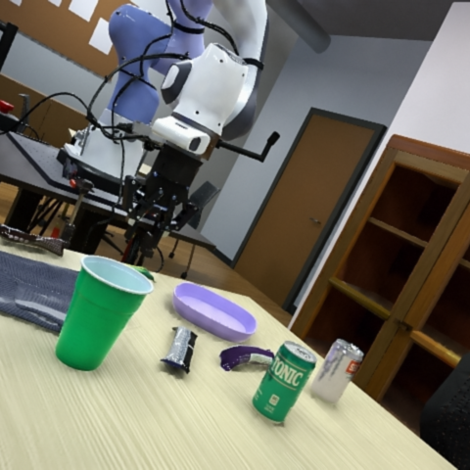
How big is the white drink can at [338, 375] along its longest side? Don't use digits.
twelve centimetres
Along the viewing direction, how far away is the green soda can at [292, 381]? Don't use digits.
sixty-four centimetres
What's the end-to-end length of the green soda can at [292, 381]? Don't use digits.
twelve centimetres
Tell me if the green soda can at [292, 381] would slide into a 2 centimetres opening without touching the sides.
no
